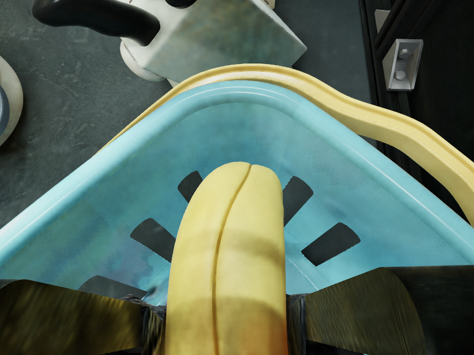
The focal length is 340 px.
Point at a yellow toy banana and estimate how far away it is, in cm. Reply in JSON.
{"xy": [242, 220], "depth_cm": 9.2}
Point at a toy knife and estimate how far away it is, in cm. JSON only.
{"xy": [98, 10], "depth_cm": 14.0}
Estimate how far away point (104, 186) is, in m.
0.13
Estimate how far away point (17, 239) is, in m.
0.12
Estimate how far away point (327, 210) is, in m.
0.17
